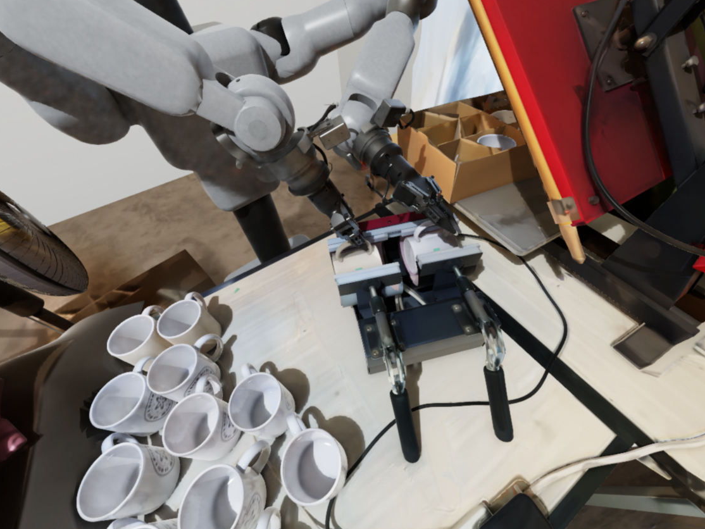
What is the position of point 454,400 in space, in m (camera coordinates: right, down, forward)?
(0.183, 0.243, 0.505)

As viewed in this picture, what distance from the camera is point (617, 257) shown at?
53.4 centimetres

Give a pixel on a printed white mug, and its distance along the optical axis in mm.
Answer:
(314, 468), 455 mm

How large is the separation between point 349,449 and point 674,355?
62.9 centimetres

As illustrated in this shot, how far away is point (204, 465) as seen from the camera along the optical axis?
47.4 centimetres

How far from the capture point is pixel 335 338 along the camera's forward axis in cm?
59.2

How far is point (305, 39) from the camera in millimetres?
576

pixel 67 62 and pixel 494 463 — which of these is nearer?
pixel 67 62

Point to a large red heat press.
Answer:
(592, 109)

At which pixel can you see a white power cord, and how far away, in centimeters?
(700, 441), 43.8 centimeters

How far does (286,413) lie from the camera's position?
1.527 feet

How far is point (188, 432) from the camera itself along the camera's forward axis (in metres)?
0.48

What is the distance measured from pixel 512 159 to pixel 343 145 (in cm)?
39.1

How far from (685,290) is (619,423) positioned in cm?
27.5

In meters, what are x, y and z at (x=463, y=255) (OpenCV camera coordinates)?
(0.209, -0.019, 0.510)

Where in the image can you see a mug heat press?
(423, 301)

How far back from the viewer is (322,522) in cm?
42.2

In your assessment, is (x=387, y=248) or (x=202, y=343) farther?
(x=387, y=248)

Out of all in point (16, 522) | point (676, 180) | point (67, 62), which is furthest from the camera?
point (676, 180)

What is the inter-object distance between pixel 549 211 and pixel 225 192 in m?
0.78

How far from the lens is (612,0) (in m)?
0.42
